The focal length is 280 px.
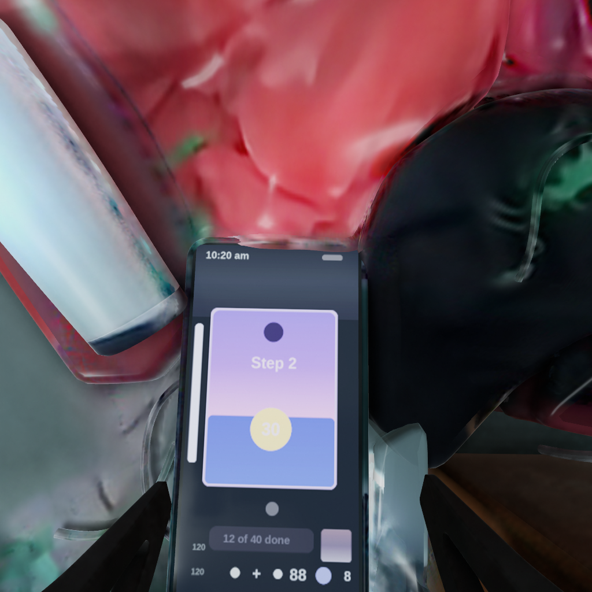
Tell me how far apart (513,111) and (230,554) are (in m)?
0.180

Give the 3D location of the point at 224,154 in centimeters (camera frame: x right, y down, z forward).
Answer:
(-3.2, -6.3, 12.3)

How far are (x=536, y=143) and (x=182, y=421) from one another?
5.97 inches

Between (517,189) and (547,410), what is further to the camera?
(547,410)

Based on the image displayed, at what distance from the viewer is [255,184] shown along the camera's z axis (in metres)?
0.113

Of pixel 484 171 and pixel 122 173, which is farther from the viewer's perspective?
pixel 122 173

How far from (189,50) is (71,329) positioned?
0.126m

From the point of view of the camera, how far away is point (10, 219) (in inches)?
3.07

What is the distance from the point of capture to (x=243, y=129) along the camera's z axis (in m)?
0.116

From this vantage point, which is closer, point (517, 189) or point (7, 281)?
point (517, 189)

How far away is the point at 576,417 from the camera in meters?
0.101

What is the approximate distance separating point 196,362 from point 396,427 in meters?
0.091

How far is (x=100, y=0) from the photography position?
0.098m

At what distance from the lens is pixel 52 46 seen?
0.098 metres

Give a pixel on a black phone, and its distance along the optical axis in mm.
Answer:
[282, 311], 120 mm

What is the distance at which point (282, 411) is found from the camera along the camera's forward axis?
4.57 inches

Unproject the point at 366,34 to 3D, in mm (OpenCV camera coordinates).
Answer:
(24, -90, 95)

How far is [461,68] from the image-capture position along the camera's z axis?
0.085 metres
